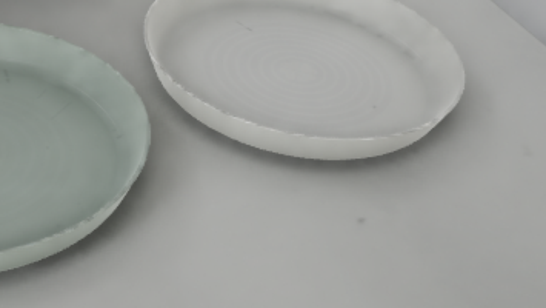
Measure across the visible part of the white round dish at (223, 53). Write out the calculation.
Actual size ≈ 18.5 cm
Edge pixels: (143, 32), (461, 96)
Size in pixels = √((461 - 143)² + (96 - 32)²) = 324 px
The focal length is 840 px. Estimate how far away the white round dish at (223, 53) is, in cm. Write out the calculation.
Distance = focal length · actual size / size in pixels = 840 · 18.5 / 324 = 48.0 cm
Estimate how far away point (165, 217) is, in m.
0.395
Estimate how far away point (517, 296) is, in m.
0.385
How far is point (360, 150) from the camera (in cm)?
43.0
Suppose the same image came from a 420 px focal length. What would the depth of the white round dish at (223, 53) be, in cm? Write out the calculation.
Distance = focal length · actual size / size in pixels = 420 · 18.5 / 324 = 24.0 cm
